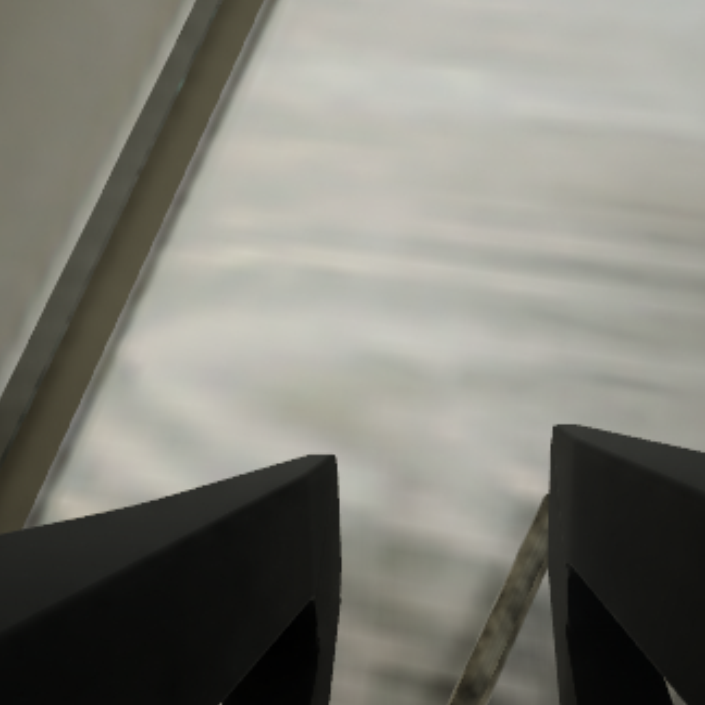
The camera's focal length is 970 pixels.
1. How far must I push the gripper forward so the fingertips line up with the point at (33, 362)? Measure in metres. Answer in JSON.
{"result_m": 0.043}
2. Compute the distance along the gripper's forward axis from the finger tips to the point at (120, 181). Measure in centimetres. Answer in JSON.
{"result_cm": 6.5}
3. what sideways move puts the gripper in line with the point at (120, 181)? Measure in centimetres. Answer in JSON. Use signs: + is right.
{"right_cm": -5.0}
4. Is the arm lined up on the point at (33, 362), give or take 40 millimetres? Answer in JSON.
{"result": false}
